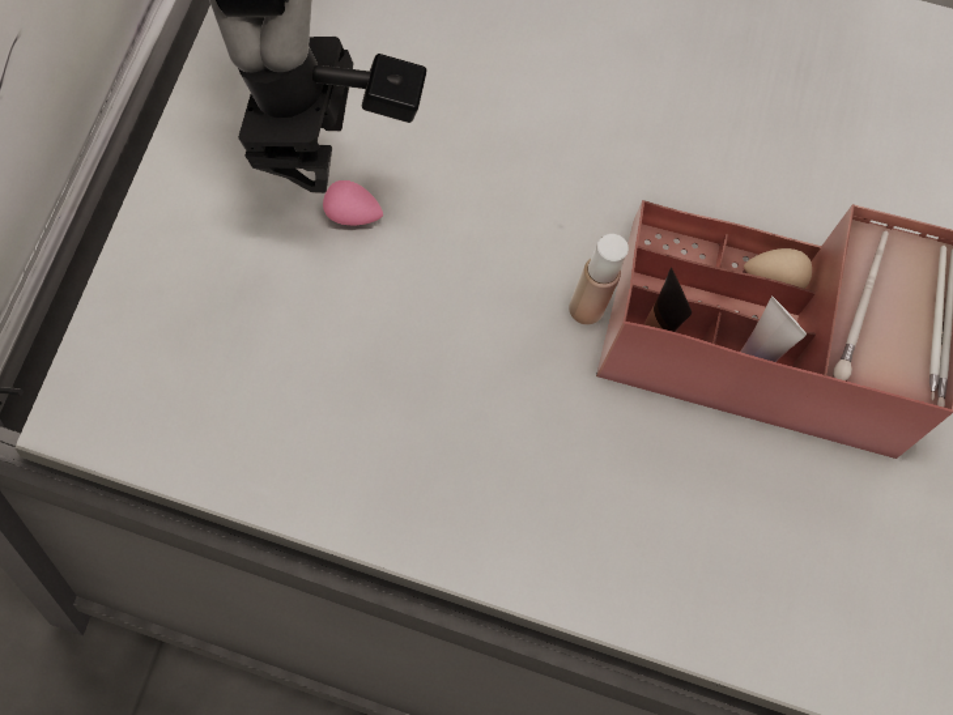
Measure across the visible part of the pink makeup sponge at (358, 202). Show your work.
Real size ≈ 5.0 cm
Opposite edges: (322, 202), (379, 202)
Size in pixels = 379 - 322 = 57 px
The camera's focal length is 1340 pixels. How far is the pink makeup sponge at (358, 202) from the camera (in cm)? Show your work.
Distance from the camera = focal length × real size / size in pixels = 1340 × 5.0 / 57 = 117.5 cm
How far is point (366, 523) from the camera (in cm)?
110.3
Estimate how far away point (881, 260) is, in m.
1.093
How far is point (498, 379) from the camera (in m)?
1.153
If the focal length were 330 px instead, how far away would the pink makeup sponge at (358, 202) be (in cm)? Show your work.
Distance from the camera = focal length × real size / size in pixels = 330 × 5.0 / 57 = 28.9 cm
